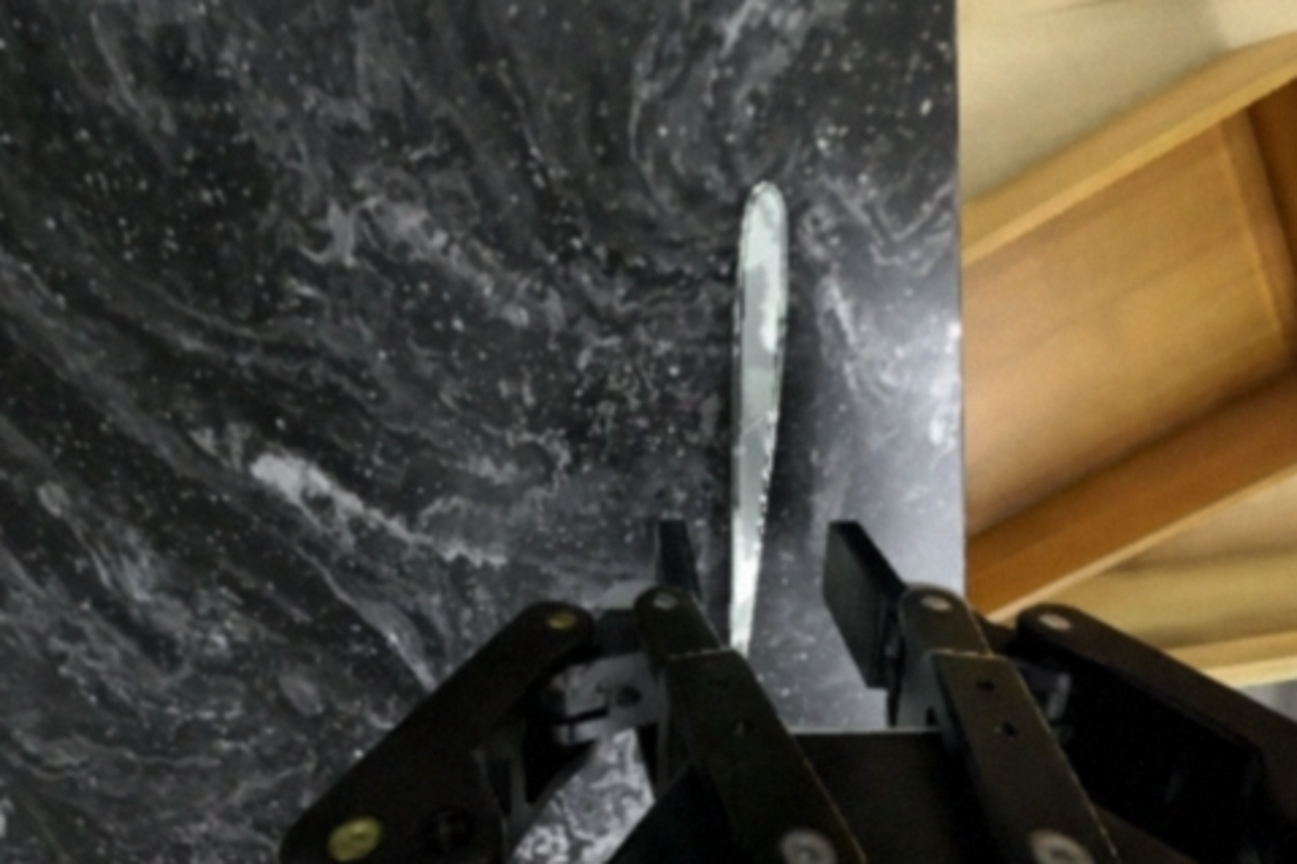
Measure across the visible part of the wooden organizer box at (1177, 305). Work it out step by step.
Actual size ~ 16.2 cm
Edges: (1091, 130), (1267, 487)
Size in the image = sqrt((1267 - 1091)**2 + (487 - 130)**2) = 398 px
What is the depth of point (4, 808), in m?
0.203
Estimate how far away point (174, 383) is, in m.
0.166
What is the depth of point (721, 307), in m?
0.163
